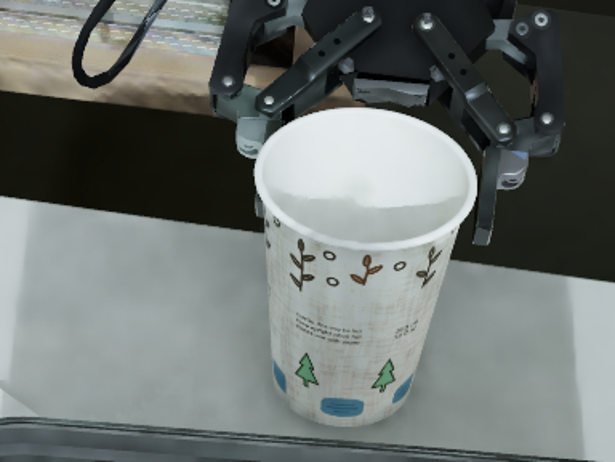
The depth of the cup near (x=337, y=225) is 101 centimeters.
Measured point to point, the cup near (x=337, y=225) and point (x=401, y=13) are 10 centimeters apart.
In this image, the depth of point (x=253, y=109) is roughly 102 centimeters.
